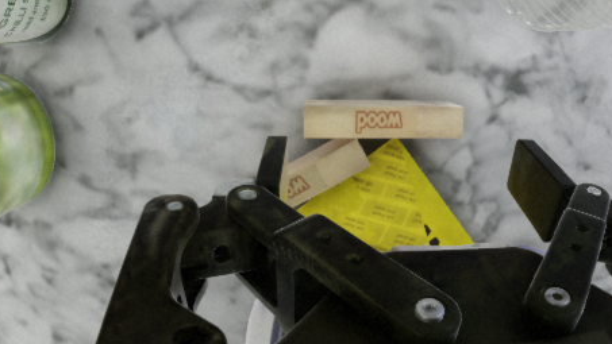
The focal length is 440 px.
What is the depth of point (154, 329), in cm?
6.9
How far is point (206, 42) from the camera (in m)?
0.215
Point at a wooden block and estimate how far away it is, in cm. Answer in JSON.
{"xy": [450, 124], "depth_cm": 19.6}
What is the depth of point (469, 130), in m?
0.222
